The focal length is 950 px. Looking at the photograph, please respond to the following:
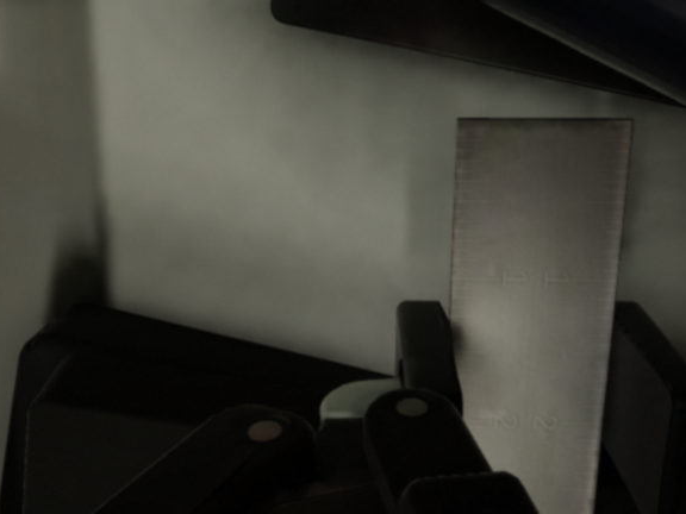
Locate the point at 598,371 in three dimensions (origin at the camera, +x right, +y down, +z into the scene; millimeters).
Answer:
(41, 19, 154)

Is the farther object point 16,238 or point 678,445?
point 16,238

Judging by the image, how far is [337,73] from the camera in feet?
0.599

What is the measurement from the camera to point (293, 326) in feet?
0.653

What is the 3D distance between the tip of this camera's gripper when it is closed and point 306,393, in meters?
0.040

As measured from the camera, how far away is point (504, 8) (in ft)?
0.456

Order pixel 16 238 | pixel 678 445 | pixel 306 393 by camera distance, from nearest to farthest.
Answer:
1. pixel 678 445
2. pixel 306 393
3. pixel 16 238

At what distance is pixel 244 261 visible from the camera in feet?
0.643

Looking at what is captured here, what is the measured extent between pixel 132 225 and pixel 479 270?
8.1 cm

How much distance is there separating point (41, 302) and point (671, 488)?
135mm

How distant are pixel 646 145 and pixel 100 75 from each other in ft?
0.351

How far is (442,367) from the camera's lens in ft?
0.444

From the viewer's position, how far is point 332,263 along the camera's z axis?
0.194m

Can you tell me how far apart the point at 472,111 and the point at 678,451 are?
0.257 ft

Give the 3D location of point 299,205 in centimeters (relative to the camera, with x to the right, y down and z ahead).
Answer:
(-0.9, -1.0, 19.1)

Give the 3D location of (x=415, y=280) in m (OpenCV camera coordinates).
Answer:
(0.015, 0.005, 0.193)

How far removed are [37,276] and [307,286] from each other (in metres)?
0.059

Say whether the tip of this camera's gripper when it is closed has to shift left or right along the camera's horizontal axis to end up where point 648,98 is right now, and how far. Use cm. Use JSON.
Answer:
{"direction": "right", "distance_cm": 2.3}

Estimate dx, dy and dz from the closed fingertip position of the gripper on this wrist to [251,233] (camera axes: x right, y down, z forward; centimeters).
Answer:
(-4.9, -2.1, 2.9)

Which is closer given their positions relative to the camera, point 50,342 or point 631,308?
point 631,308

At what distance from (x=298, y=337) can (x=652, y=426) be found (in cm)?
8.4

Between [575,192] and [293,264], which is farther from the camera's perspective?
[293,264]

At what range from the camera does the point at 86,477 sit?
16.6cm

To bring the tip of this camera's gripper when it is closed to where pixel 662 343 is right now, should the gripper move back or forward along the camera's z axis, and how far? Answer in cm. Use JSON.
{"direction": "back", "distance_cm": 2.2}

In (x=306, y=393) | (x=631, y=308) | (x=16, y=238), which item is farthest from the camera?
(x=16, y=238)

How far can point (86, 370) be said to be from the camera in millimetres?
173

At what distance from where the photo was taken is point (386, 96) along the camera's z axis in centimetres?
18.3
